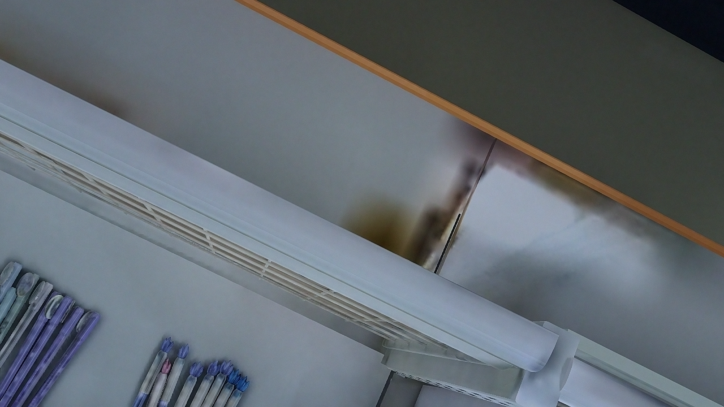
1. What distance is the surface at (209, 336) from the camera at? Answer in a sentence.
I'd say 760 mm.
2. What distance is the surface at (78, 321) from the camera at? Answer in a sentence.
I'd say 735 mm.
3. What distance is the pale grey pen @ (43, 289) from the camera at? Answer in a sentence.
I'd say 724 mm.
